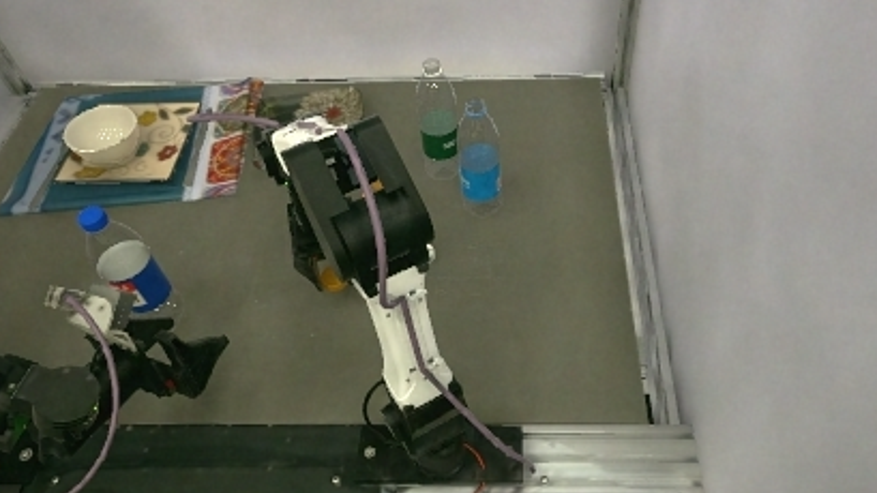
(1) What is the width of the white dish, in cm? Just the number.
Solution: 13
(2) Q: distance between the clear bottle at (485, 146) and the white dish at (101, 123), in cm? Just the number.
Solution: 73
